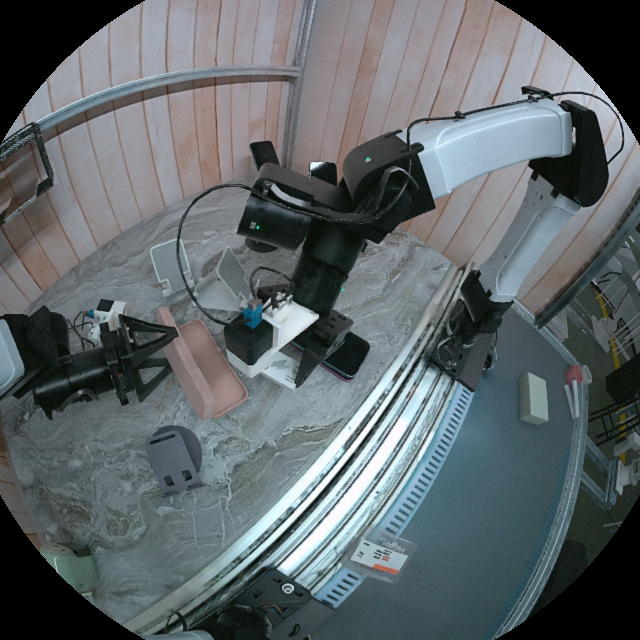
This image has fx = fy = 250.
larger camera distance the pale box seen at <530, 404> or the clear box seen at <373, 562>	the pale box
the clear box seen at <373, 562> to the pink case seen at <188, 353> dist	360 millimetres
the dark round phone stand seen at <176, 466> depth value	246 millimetres
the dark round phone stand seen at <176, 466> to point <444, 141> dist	442 millimetres
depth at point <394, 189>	160 millimetres
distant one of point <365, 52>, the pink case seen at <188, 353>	point <365, 52>
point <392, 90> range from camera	462 millimetres
